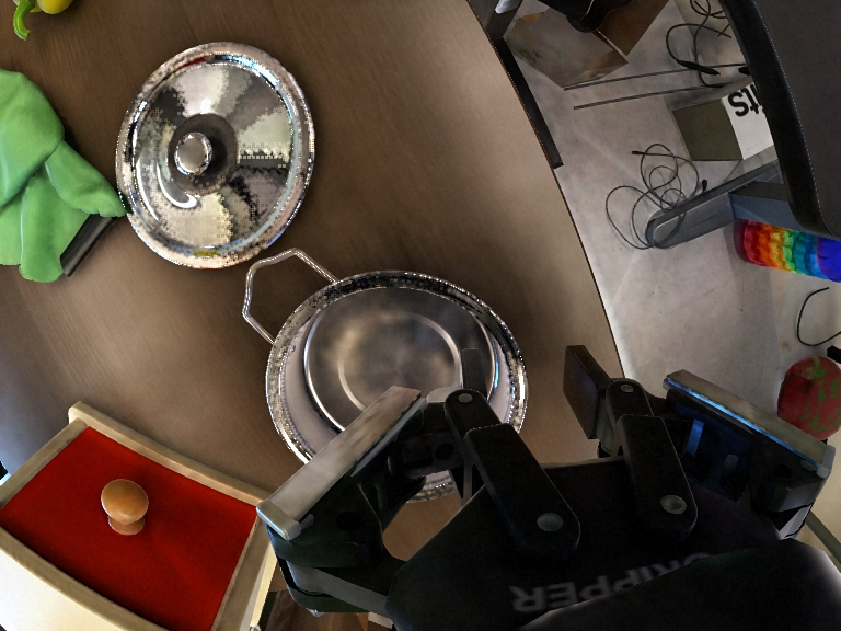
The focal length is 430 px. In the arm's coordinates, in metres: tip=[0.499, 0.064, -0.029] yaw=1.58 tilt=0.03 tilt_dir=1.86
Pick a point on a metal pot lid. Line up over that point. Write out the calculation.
Metal pot lid: at (219, 107)
Where the gripper would land: (513, 353)
Gap right in the picture ≈ -0.117 m
Gap up in the picture ≈ 0.114 m
Picture right, in the arm's axes = (cos(yaw), sin(yaw)) = (cos(1.58), sin(1.58)) = (-0.009, 1.000)
Picture up, in the arm's axes = (-sin(yaw), cos(yaw)) = (-1.000, -0.009)
Move = gap right · picture right + gap up · picture up = -0.117 · (-0.009, 1.000) + 0.114 · (-1.000, -0.009) = (-0.113, -0.118) m
Goal = tip + move = (0.499, 0.064) + (-0.113, -0.118) = (0.386, -0.054) m
Distance to move = √((-0.113)² + (-0.118)²) = 0.163 m
Lined up before moving (within 0.02 m)? 0.163 ≥ 0.02, so no
